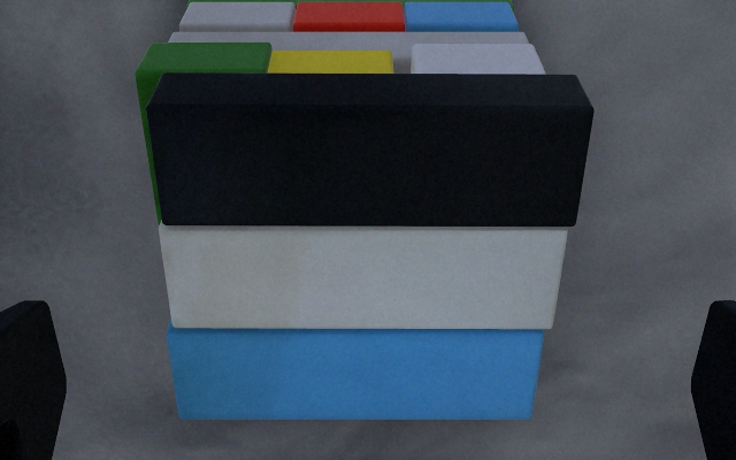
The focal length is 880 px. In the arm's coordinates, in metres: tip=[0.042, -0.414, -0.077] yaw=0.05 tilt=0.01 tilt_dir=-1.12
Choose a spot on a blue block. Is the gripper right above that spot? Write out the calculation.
Blue block: pixel (491, 18)
Going straight down, the gripper lands at: (378, 302)
Offset right in the picture ≈ 0.016 m
Offset up in the picture ≈ 0.026 m
Picture right, in the arm's axes = (cos(yaw), sin(yaw)) = (cos(0.05), sin(0.05)) = (0.999, 0.050)
Picture up, in the arm's axes = (-sin(yaw), cos(yaw)) = (-0.050, 0.999)
Move = offset right × picture right + offset up × picture up = 0.016 × (0.999, 0.050) + 0.026 × (-0.050, 0.999) = (0.015, 0.027) m
New position = tip + move = (0.042, -0.414) + (0.015, 0.027) = (0.057, -0.387) m
Distance to move = √(0.015² + 0.027²) = 0.031 m
Lined up (within 0.02 m)? 0.031 ≥ 0.02, so no
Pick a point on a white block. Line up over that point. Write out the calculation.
White block: pixel (480, 271)
Going straight down, the gripper lands at: (378, 302)
Offset right in the picture ≈ 0.012 m
Offset up in the picture ≈ 0.004 m
Picture right, in the arm's axes = (cos(yaw), sin(yaw)) = (cos(0.05), sin(0.05)) = (0.999, 0.050)
Picture up, in the arm's axes = (-sin(yaw), cos(yaw)) = (-0.050, 0.999)
Move = offset right × picture right + offset up × picture up = 0.012 × (0.999, 0.050) + 0.004 × (-0.050, 0.999) = (0.012, 0.005) m
New position = tip + move = (0.042, -0.414) + (0.012, 0.005) = (0.054, -0.409) m
Distance to move = √(0.012² + 0.005²) = 0.013 m
Lined up before the move (within 0.02 m)? 0.013 < 0.02, so yes
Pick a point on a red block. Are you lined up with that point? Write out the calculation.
Red block: pixel (308, 12)
Going straight down, the gripper lands at: (378, 302)
Offset right in the picture ≈ -0.011 m
Offset up in the picture ≈ 0.026 m
Picture right, in the arm's axes = (cos(yaw), sin(yaw)) = (cos(0.05), sin(0.05)) = (0.999, 0.050)
Picture up, in the arm's axes = (-sin(yaw), cos(yaw)) = (-0.050, 0.999)
Move = offset right × picture right + offset up × picture up = -0.011 × (0.999, 0.050) + 0.026 × (-0.050, 0.999) = (-0.012, 0.025) m
New position = tip + move = (0.042, -0.414) + (-0.012, 0.025) = (0.030, -0.389) m
Distance to move = √((-0.012)² + 0.025²) = 0.028 m
Lined up (within 0.02 m)? 0.028 ≥ 0.02, so no
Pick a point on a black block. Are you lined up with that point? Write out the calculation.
Black block: pixel (269, 143)
Going straight down, the gripper lands at: (378, 302)
Offset right in the picture ≈ -0.013 m
Offset up in the picture ≈ 0.024 m
Picture right, in the arm's axes = (cos(yaw), sin(yaw)) = (cos(0.05), sin(0.05)) = (0.999, 0.050)
Picture up, in the arm's axes = (-sin(yaw), cos(yaw)) = (-0.050, 0.999)
Move = offset right × picture right + offset up × picture up = -0.013 × (0.999, 0.050) + 0.024 × (-0.050, 0.999) = (-0.014, 0.023) m
New position = tip + move = (0.042, -0.414) + (-0.014, 0.023) = (0.028, -0.391) m
Distance to move = √((-0.014)² + 0.023²) = 0.027 m
Lined up (within 0.02 m)? 0.027 ≥ 0.02, so no
